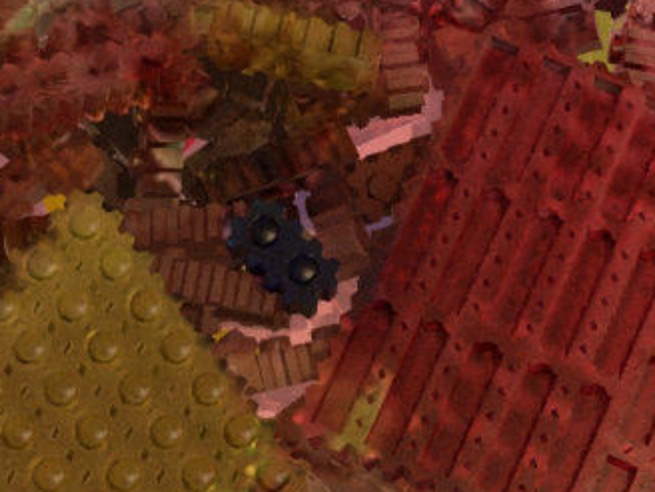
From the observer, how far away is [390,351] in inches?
11.53

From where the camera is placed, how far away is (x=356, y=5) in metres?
0.318

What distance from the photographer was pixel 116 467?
284mm

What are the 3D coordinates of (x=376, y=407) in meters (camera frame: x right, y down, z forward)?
(0.006, 0.021, 0.288)

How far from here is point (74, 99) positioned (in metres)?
0.296

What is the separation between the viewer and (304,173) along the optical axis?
30.9cm

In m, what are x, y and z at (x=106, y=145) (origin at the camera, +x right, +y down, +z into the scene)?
(-0.032, -0.015, 0.322)

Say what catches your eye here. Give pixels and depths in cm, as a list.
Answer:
- yellow block plate (140, 469): 28.4 cm
- dark toy block (300, 289): 29.4 cm
- red block plate (618, 199): 30.2 cm

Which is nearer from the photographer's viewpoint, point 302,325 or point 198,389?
point 198,389

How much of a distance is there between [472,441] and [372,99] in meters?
0.054

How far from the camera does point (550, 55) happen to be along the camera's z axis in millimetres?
305

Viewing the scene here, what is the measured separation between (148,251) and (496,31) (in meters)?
0.057

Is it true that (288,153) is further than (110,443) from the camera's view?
Yes

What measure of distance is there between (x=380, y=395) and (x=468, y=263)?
23 millimetres

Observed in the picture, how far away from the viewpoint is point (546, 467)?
28.7 cm

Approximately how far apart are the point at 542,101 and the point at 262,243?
0.147 ft

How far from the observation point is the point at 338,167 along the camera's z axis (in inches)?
12.09
